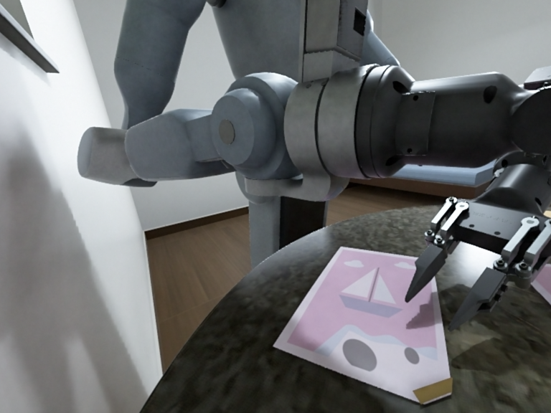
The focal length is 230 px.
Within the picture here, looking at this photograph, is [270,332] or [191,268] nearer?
[270,332]

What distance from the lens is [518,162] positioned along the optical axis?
0.666ft

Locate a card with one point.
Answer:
[363,338]

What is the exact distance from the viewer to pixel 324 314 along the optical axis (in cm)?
21.8

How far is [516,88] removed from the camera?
8.9 centimetres

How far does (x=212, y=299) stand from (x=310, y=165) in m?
1.50

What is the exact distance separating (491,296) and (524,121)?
136mm

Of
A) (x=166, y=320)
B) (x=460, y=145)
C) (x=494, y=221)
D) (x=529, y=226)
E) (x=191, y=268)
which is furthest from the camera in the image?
(x=191, y=268)

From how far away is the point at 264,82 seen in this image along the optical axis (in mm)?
177

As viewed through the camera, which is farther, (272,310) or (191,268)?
(191,268)

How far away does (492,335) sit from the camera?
0.553ft

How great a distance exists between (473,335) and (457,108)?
0.18 m

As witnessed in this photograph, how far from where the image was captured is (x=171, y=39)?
402mm

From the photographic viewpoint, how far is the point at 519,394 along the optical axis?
0.13 metres

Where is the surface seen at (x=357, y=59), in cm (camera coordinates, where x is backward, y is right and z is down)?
(-16.3, 6.1, -10.8)

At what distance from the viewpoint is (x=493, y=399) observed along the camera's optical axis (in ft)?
0.42

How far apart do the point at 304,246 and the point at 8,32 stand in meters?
0.53

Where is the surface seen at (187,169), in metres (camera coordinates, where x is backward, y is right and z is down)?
(-0.248, -0.086, -0.037)
